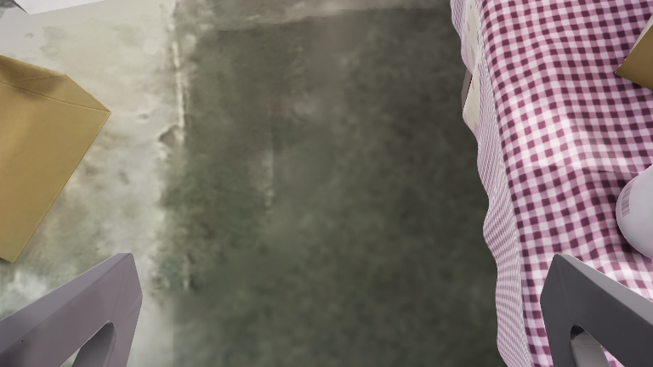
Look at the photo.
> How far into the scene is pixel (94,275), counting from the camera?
Roughly 9.7 centimeters.
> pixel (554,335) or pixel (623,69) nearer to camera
Pixel (554,335).
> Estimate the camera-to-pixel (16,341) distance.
Roughly 7.4 centimeters.
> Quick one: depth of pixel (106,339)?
Roughly 10.3 centimeters.
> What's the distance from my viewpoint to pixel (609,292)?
Roughly 8.8 centimeters.
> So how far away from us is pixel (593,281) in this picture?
Roughly 9.3 centimeters.
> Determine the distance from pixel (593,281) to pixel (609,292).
Roughly 0.5 centimeters.
